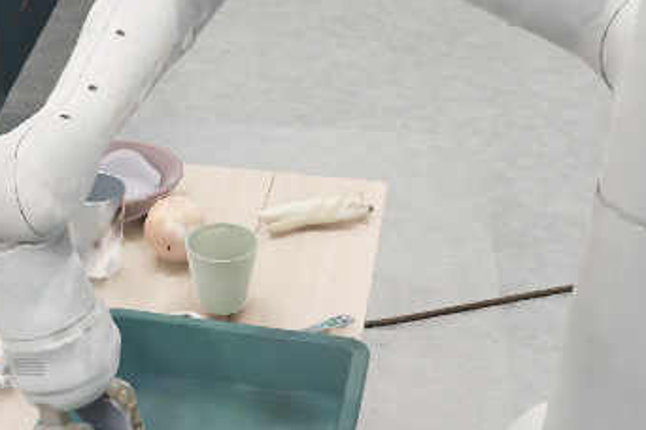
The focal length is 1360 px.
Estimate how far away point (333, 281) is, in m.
1.533
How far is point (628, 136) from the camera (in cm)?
119.2
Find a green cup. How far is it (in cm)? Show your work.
Position in the image: (214, 263)
Edge pixels: (221, 222), (221, 314)
Size in pixels = 314 - 222 = 92 px
True size ≈ 10.3 cm
Depth = focal length * true size / size in pixels = 1360 * 10.3 / 92 = 152.3 cm
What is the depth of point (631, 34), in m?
1.192
